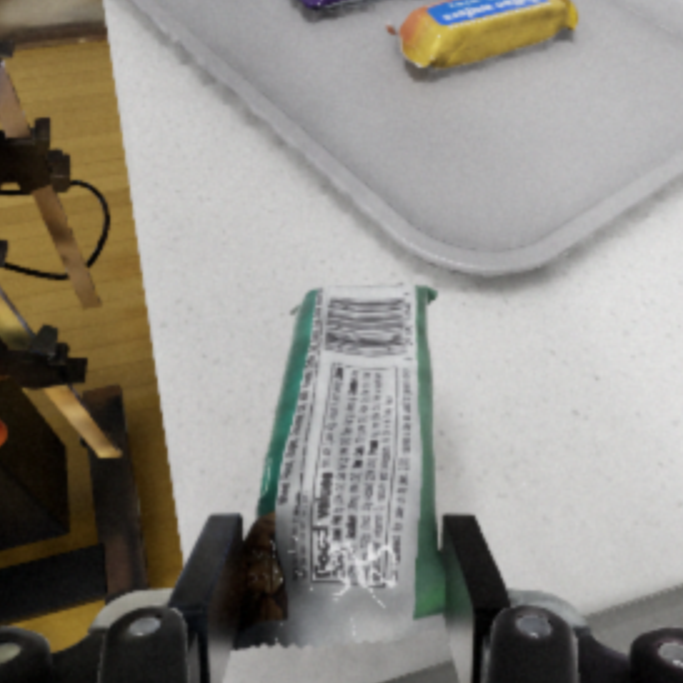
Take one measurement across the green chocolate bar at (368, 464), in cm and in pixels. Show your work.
Real size ≈ 4.0 cm
Endpoints: (262, 468), (434, 463)
Apparent size = √((434 - 262)² + (468 - 463)²) = 172 px
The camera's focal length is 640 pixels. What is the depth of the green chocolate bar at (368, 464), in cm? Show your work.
Depth = focal length × real size / apparent size = 640 × 4.0 / 172 = 14.9 cm
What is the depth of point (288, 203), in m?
0.332
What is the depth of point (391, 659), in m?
0.214
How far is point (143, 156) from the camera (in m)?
0.349
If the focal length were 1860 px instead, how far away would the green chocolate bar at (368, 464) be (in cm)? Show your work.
Depth = focal length × real size / apparent size = 1860 × 4.0 / 172 = 43.3 cm
